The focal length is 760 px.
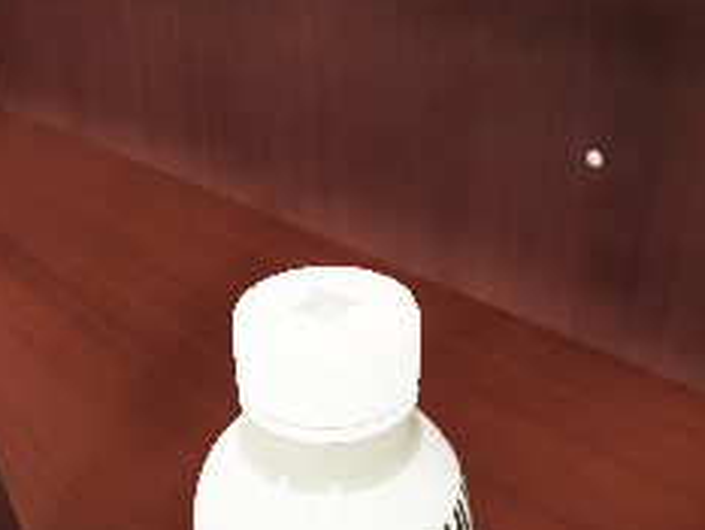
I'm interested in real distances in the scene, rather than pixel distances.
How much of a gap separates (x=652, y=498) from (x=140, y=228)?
51.5 centimetres

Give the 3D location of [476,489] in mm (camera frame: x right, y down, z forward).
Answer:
(67, 119, 389)

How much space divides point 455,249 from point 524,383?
0.447ft

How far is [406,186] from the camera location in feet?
1.927

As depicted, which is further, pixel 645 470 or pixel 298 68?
pixel 298 68

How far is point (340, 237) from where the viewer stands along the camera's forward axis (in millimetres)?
665

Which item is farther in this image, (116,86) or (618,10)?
(116,86)

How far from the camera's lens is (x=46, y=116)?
41.12 inches

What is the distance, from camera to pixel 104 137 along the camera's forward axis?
3.044 ft

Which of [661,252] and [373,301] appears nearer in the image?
[373,301]

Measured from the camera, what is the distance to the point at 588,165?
467 millimetres

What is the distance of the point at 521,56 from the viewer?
47.4cm

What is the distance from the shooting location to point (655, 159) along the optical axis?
0.432m

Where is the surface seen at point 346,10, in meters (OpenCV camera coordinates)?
(-0.004, -0.198, 0.567)

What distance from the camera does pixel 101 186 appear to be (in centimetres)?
80.8

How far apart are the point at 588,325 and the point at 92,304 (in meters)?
0.374

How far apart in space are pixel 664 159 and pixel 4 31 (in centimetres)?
102.8
